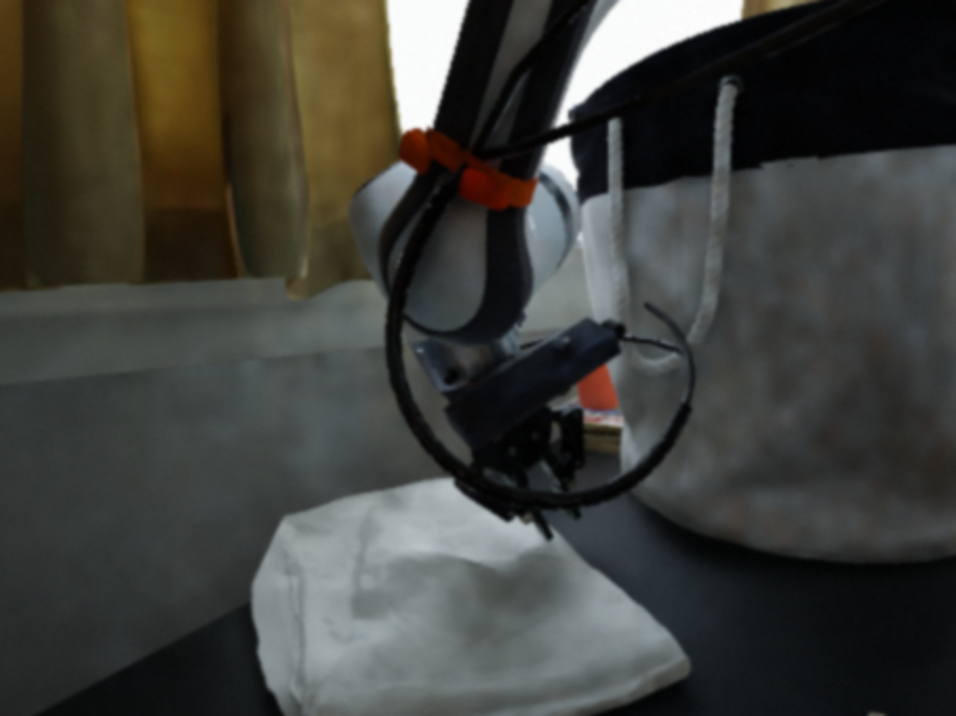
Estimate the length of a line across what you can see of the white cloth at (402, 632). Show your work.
True size ≈ 26.0 cm
Endpoints: (263, 677), (596, 570)
Size in pixels = √((596 - 263)² + (677 - 570)²) = 350 px
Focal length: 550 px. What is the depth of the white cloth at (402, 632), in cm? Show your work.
Distance from the camera = focal length × true size / size in pixels = 550 × 26.0 / 350 = 40.9 cm
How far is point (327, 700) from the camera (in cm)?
31.0
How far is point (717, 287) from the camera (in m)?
0.46
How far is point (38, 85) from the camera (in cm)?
42.7
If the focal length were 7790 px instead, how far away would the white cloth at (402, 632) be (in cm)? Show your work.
Distance from the camera = focal length × true size / size in pixels = 7790 × 26.0 / 350 = 578.7 cm
